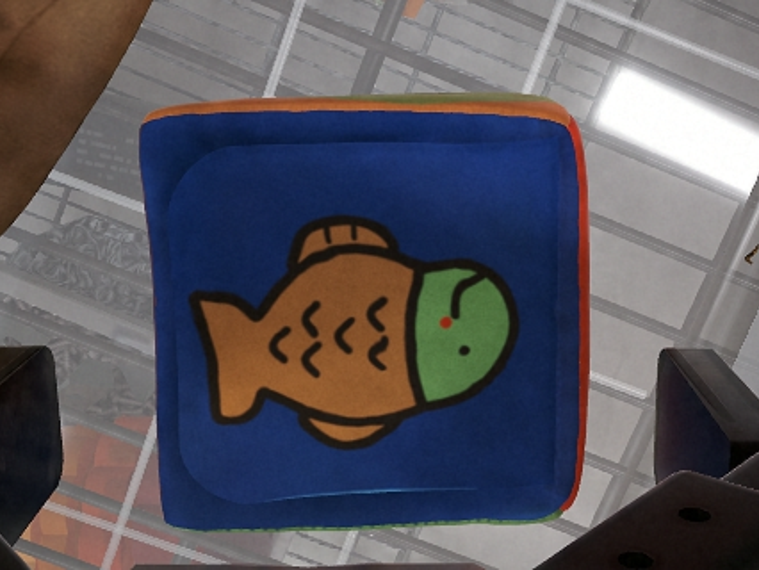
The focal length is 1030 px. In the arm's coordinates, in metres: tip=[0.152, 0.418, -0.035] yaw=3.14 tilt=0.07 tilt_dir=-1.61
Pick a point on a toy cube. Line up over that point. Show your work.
Toy cube: pixel (382, 305)
Going straight down, the gripper lands at: (367, 352)
Gap right in the image ≈ 0.003 m
Gap up in the image ≈ 0.008 m
Image right, in the arm's axes = (cos(yaw), sin(yaw)) = (cos(3.14), sin(3.14)) = (-1.000, 0.002)
Image up, in the arm's axes = (-sin(yaw), cos(yaw)) = (-0.002, -1.000)
Move = gap right × image right + gap up × image up = 0.003 × (-1.000, 0.002) + 0.008 × (-0.002, -1.000) = (-0.003, -0.008) m
New position = tip + move = (0.152, 0.418) + (-0.003, -0.008) = (0.149, 0.410) m
Length of the move = √((-0.003)² + (-0.008)²) = 0.009 m
Lined up before the move (within 0.02 m)? 0.009 < 0.02, so yes
